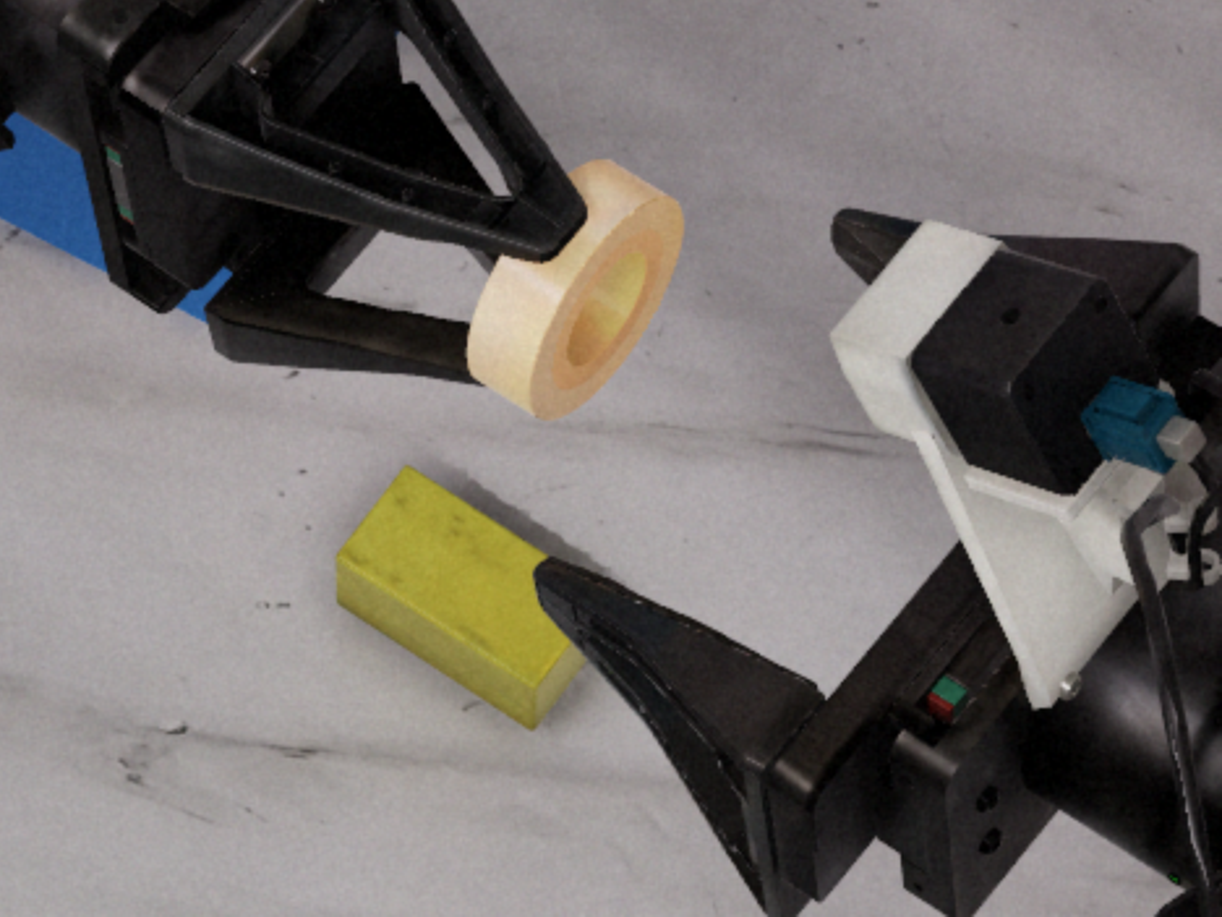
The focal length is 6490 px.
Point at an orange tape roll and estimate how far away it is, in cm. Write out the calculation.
Location: (583, 317)
Opposite edges: (506, 398), (643, 180)
Span in the image = √((643 − 506)² + (398 − 180)²) = 257 px
Actual span ≈ 5.1 cm
Distance from the camera = focal length × actual span / span in the image = 6490 × 5.1 / 257 = 128.8 cm
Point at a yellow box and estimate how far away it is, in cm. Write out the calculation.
Location: (473, 570)
Opposite edges: (359, 525), (579, 669)
Span in the image = √((579 − 359)² + (669 − 525)²) = 263 px
Actual span ≈ 6.2 cm
Distance from the camera = focal length × actual span / span in the image = 6490 × 6.2 / 263 = 153.0 cm
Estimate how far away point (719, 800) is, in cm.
125.7
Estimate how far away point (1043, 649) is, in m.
1.200
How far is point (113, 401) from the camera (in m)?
1.573
